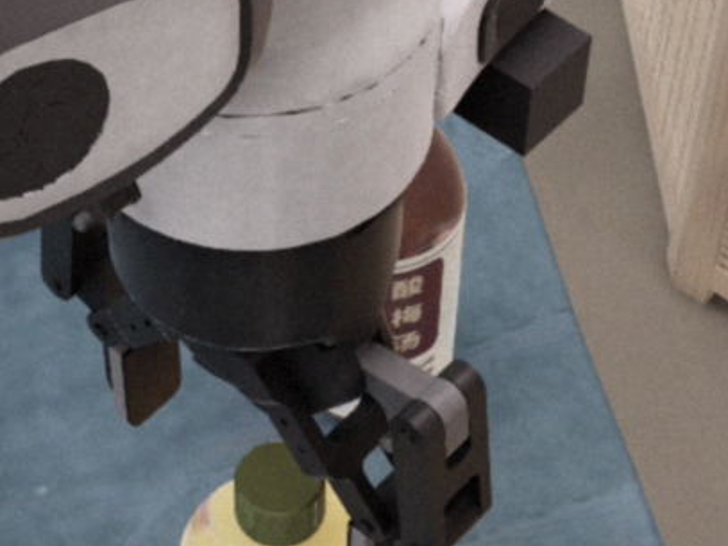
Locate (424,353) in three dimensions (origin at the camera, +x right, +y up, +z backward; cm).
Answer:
(2.5, -3.3, -92.0)

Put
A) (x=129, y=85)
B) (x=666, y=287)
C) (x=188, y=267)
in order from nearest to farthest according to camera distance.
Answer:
(x=129, y=85)
(x=188, y=267)
(x=666, y=287)

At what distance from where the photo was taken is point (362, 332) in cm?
57.2

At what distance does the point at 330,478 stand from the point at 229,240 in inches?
4.22

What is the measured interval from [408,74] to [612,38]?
165.6 cm

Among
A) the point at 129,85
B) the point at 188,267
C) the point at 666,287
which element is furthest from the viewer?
the point at 666,287

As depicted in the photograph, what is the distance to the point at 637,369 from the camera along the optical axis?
189.2 cm

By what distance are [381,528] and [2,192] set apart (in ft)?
0.722

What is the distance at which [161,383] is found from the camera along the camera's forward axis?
0.682 m

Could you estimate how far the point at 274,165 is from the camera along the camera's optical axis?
0.495 metres

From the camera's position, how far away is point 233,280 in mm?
536

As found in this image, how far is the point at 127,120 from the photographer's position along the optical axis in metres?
0.423

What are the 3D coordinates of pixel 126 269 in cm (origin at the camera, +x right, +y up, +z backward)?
(-5.9, 0.1, -56.0)

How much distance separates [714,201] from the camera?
6.012ft

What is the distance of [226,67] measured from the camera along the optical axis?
43.4cm

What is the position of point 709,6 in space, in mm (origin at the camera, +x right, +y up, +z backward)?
(273, 211, -1773)

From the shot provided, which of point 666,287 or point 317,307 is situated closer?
point 317,307

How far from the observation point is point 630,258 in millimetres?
1965

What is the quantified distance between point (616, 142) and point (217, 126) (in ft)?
5.208

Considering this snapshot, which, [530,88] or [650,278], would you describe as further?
[650,278]

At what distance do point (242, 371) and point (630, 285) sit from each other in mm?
1383

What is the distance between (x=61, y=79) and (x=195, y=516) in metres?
0.320
